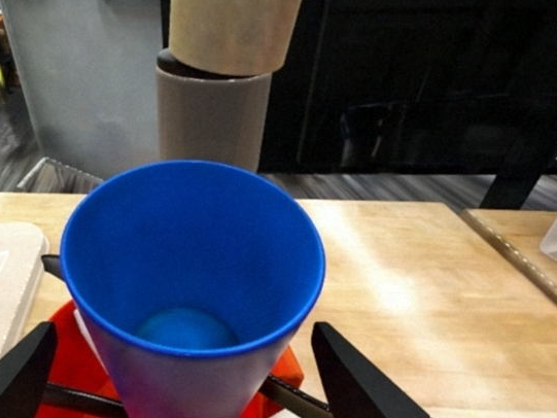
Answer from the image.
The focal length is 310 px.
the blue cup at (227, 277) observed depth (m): 0.159
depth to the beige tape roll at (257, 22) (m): 0.130
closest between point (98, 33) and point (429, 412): point (429, 412)
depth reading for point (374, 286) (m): 0.376
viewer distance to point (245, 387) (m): 0.096
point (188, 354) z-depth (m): 0.069
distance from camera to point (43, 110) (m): 1.413
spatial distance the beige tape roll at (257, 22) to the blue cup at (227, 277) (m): 0.120
